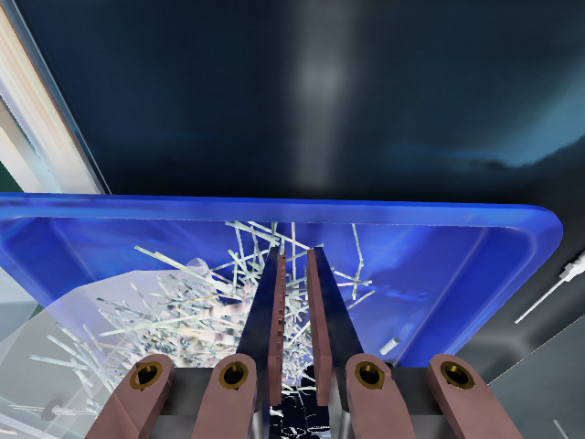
Camera distance of the surface at (582, 116)? Say it as you would aloud.
Four inches
the depth at the black end cap at pixel (292, 428)? Say it as you would aloud.
Nine inches
Estimate how far the black end cap at pixel (292, 428) lies from the surface at (536, 180) in the physical scene. Say it as you would aloud.
Eleven inches
Give the depth of the surface at (126, 5) relative to the camera. Say it as you would aloud.
Three inches
Depth reading at the surface at (352, 178)? Say it as you would aloud.
Five inches
Which one's nearer, the surface at (549, 15) or the surface at (536, 180)?
The surface at (549, 15)
how far is the surface at (549, 15) from the surface at (582, 116) in real life
Say it as you would aloud.
Two inches
distance camera the surface at (396, 85)
Say it as you would aloud.
Four inches
